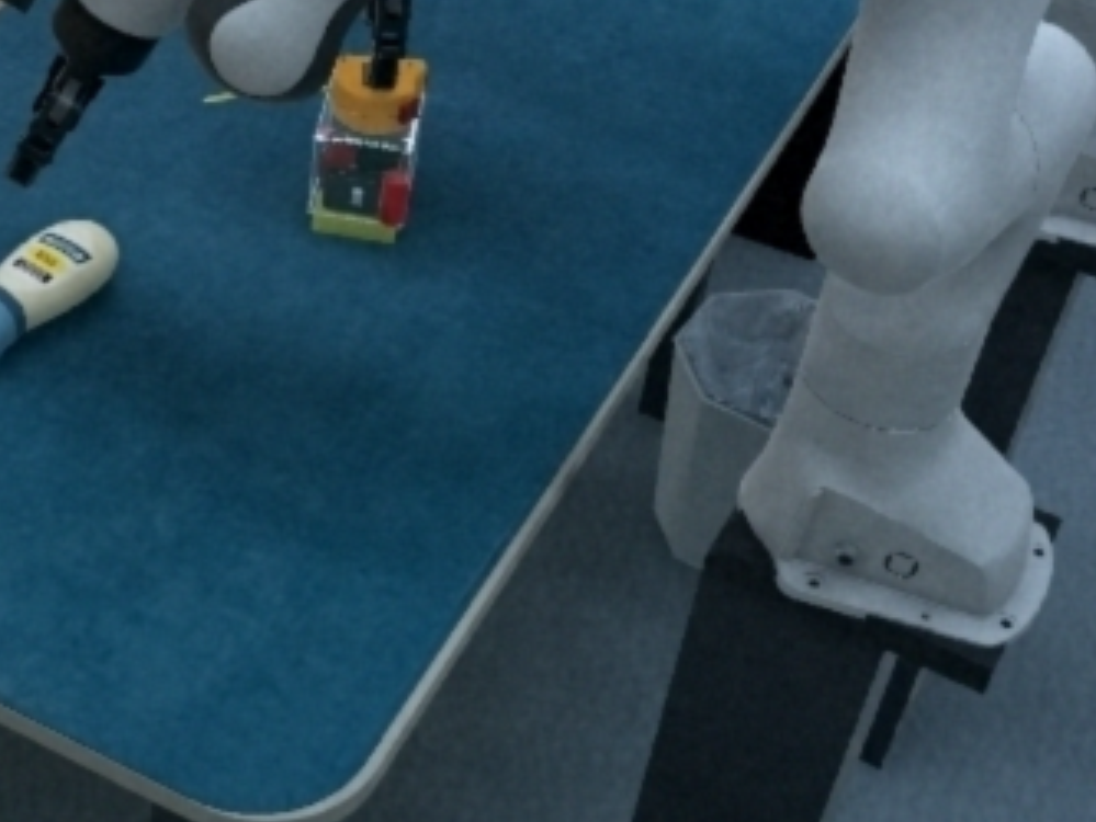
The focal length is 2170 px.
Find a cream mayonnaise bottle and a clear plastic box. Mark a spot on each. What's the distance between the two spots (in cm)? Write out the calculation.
Cream mayonnaise bottle: at (80, 264), depth ~ 171.7 cm
Clear plastic box: at (373, 192), depth ~ 179.4 cm
Difference in the image plane ~ 24.3 cm
Depth difference = 179.4 - 171.7 = 7.7 cm
Distance = sqrt(difference in the image plane**2 + depth difference**2) = sqrt(24.3**2 + 7.7**2) = 25.5 cm
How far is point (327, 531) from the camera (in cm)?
157.6
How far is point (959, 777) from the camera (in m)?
2.34
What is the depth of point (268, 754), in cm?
142.3
